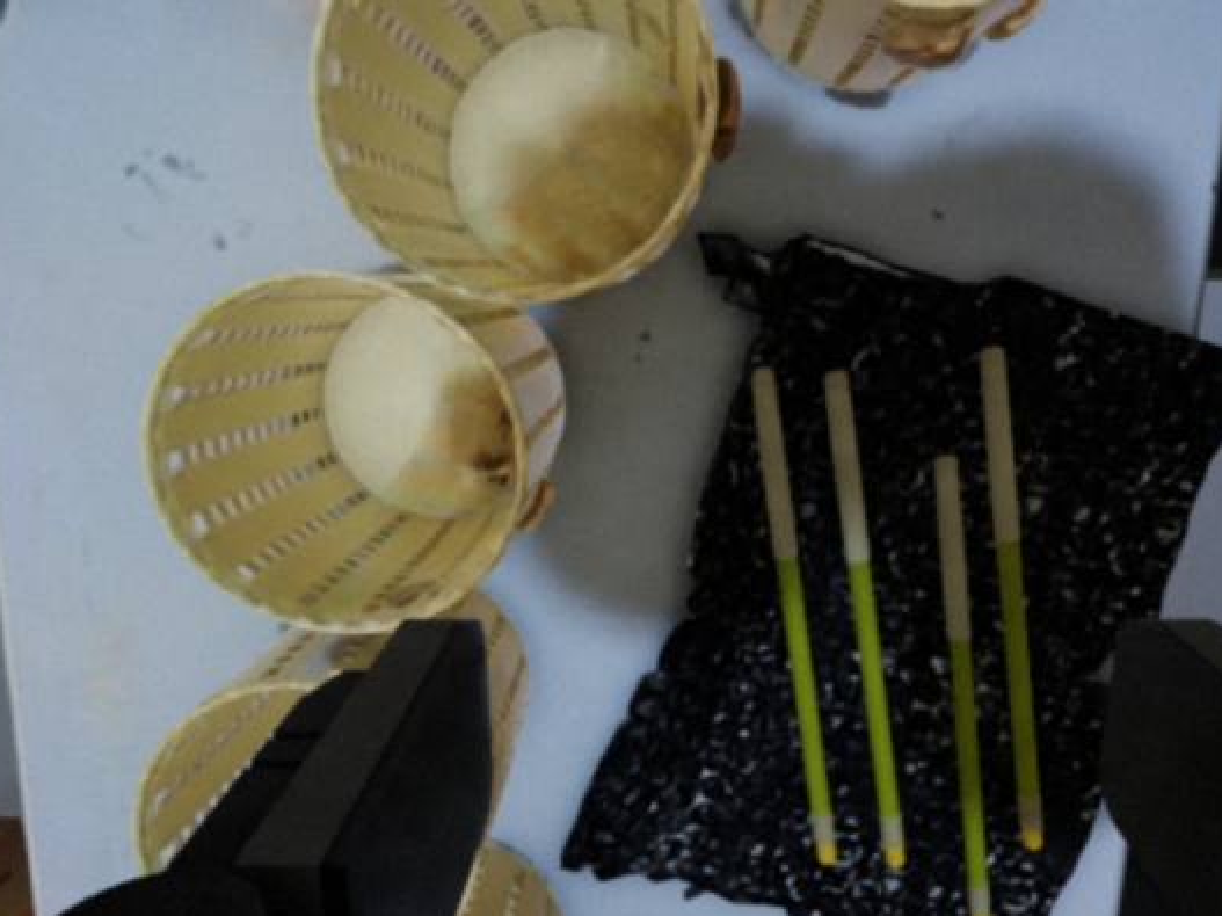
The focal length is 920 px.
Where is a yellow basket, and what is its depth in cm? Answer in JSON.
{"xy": [587, 207], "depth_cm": 28.7}
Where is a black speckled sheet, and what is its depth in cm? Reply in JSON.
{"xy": [680, 778], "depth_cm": 32.3}
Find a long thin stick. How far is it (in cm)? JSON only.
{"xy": [951, 492], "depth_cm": 30.0}
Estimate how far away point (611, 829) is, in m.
0.325
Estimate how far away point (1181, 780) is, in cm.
7.9
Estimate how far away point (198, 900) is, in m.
0.049
